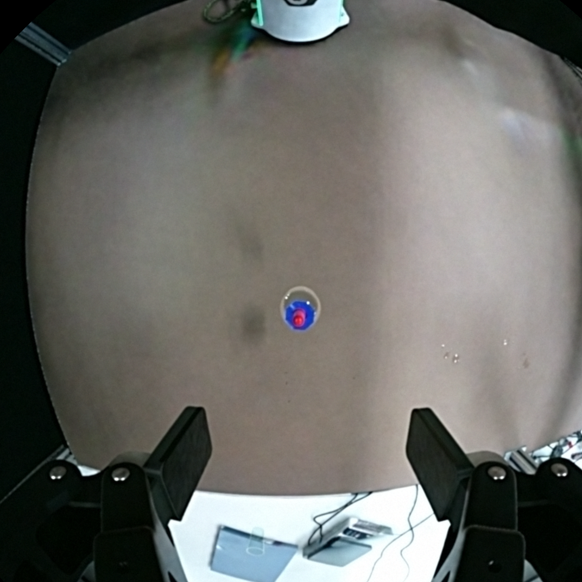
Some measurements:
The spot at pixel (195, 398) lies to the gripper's left.
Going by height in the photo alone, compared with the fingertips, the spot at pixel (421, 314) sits higher.
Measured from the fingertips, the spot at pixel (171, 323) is 42 cm away.
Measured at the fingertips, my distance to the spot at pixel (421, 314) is 41 cm.
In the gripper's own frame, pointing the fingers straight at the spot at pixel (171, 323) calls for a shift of 24 cm left and 3 cm down.
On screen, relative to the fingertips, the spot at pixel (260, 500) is lower.
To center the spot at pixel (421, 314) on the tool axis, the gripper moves 20 cm right and 2 cm down.
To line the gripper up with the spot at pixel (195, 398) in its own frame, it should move 21 cm left and 18 cm down.
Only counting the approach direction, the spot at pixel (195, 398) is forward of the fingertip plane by 35 cm.
